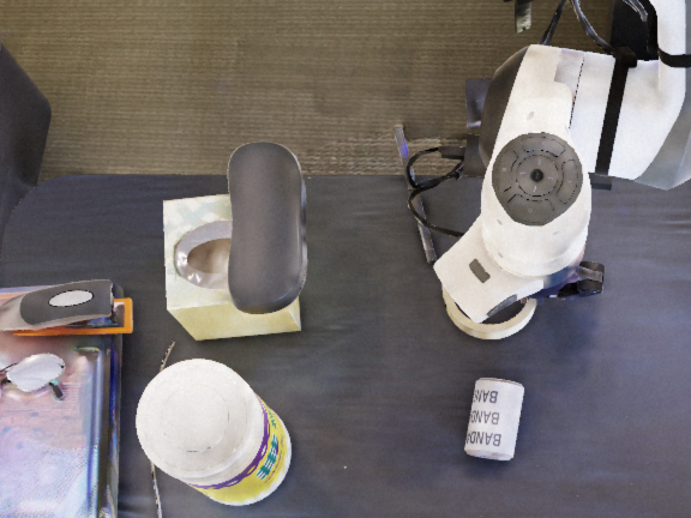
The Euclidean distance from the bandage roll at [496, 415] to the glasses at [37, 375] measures 0.45 m.
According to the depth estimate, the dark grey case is 1.35 m from the camera.
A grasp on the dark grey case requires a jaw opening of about 0.07 m.
